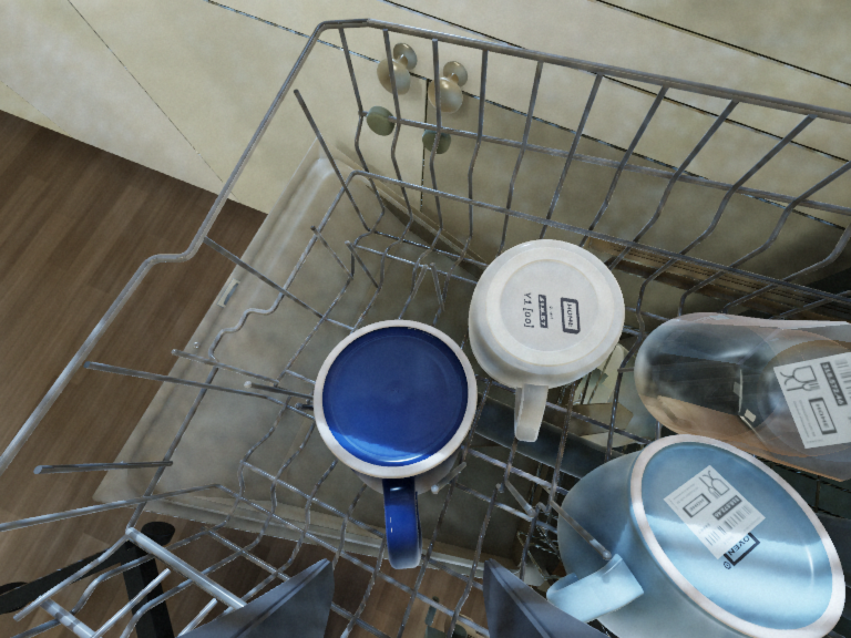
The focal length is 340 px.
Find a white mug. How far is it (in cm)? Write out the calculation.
Position in the image: (542, 345)
Edges: (491, 376), (595, 256)
Apparent size = sqrt((595 - 491)**2 + (376 - 256)**2) = 159 px
True size ~ 9.7 cm
Depth = focal length * true size / apparent size = 340 * 9.7 / 159 = 20.7 cm
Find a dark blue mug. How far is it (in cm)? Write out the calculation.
Position in the image: (407, 378)
Edges: (313, 409), (454, 462)
Apparent size = sqrt((454 - 313)**2 + (462 - 409)**2) = 151 px
True size ~ 8.4 cm
Depth = focal length * true size / apparent size = 340 * 8.4 / 151 = 18.9 cm
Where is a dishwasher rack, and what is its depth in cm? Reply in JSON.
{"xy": [575, 450], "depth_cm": 28.6}
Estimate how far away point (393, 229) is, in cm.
45.4
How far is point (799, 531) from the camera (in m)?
0.143
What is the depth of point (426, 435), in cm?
16.6
